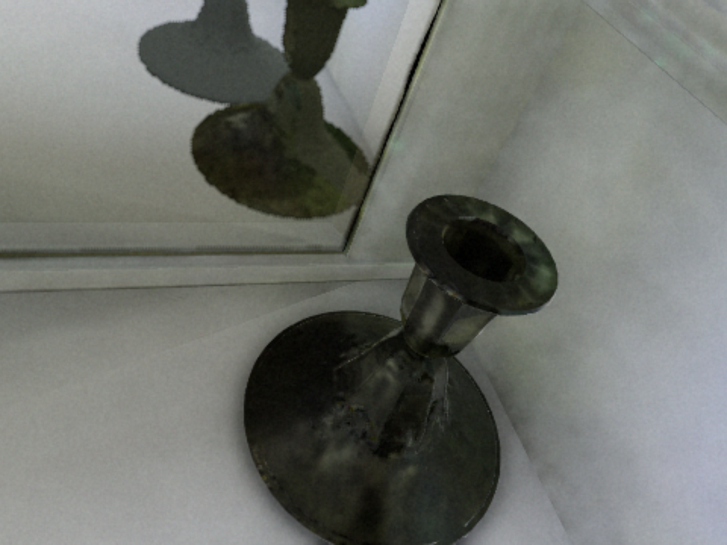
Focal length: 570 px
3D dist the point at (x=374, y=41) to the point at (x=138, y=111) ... 7.5 centimeters
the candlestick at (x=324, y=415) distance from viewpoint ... 18.0 centimeters
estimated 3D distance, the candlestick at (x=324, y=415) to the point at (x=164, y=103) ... 10.8 centimeters
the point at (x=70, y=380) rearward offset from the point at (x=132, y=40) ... 2.7 centimeters
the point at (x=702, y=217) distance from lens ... 15.1 centimeters
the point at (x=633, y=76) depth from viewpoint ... 16.8 centimeters
